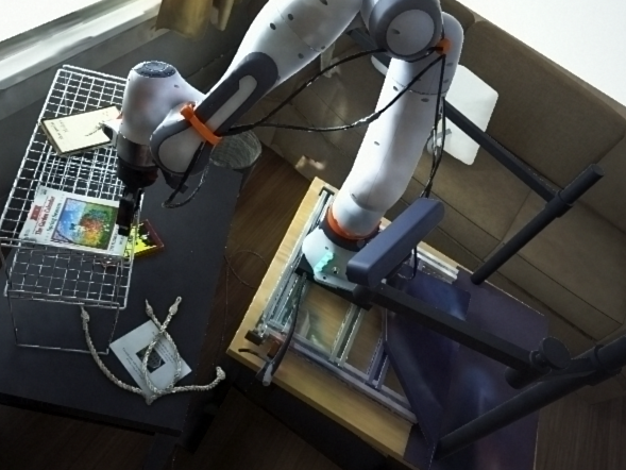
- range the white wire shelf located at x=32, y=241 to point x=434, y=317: 0.75 m
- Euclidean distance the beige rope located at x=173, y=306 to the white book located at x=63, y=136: 0.52 m
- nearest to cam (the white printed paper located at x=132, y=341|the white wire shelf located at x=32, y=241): the white wire shelf
